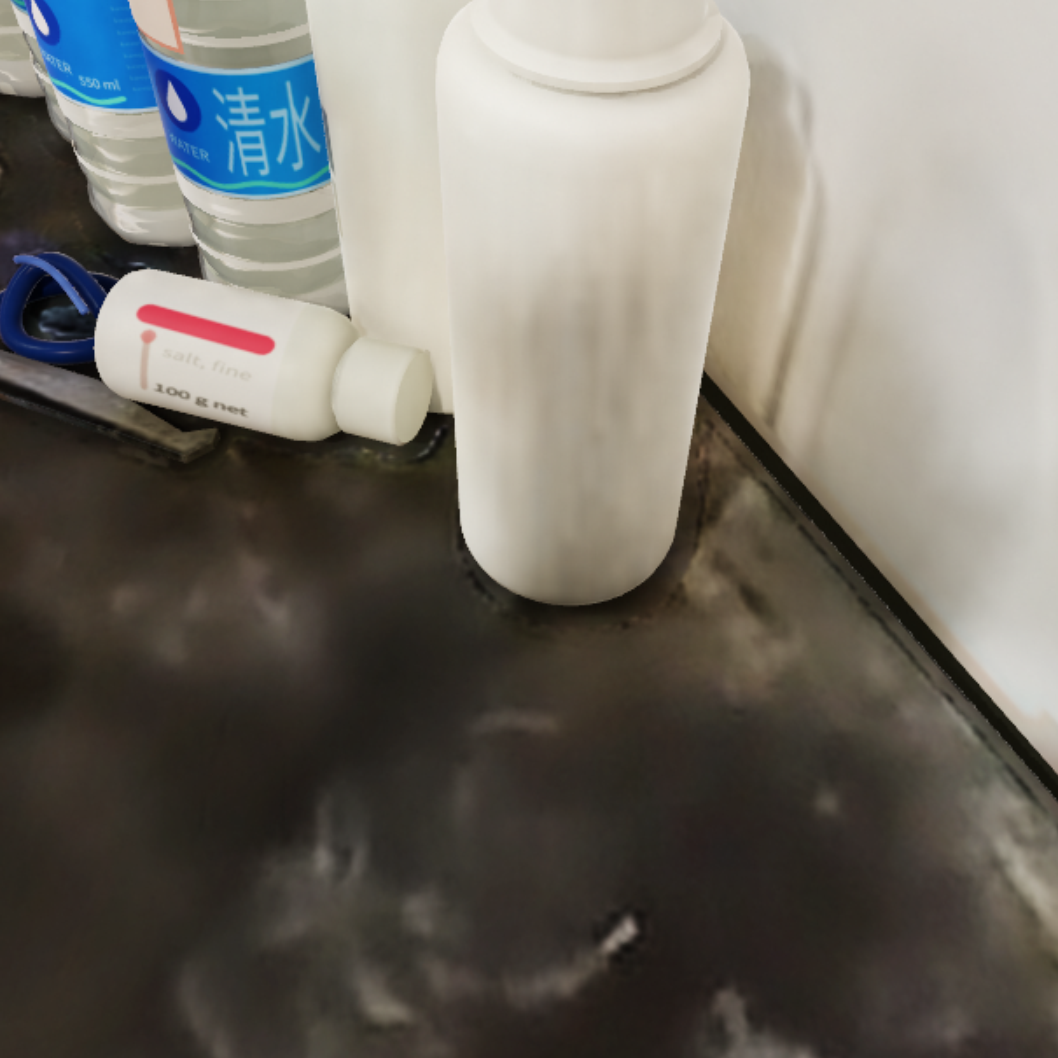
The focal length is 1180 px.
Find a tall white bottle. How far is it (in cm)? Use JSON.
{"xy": [588, 70], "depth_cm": 22.4}
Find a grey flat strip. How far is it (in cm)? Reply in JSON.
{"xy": [128, 418], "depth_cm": 38.5}
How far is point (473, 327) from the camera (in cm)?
27.8
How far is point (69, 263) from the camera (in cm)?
40.9
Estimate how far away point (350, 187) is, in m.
0.34
